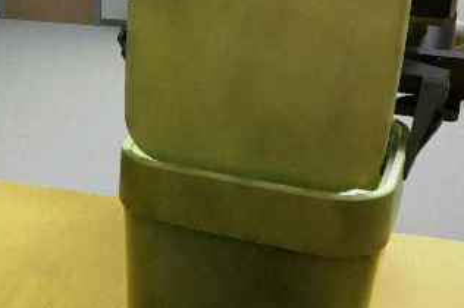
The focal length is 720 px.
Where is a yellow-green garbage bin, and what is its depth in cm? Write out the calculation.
Pixel: (287, 239)
Edge pixels: (119, 193), (399, 207)
Size in pixels = √((399 - 119)² + (207 - 193)²) = 280 px
Physical size ≈ 20.7 cm
Distance from the camera = focal length · physical size / size in pixels = 720 · 20.7 / 280 = 53.2 cm
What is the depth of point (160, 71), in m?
0.527
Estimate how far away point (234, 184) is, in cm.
51.1
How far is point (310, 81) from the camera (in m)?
0.485
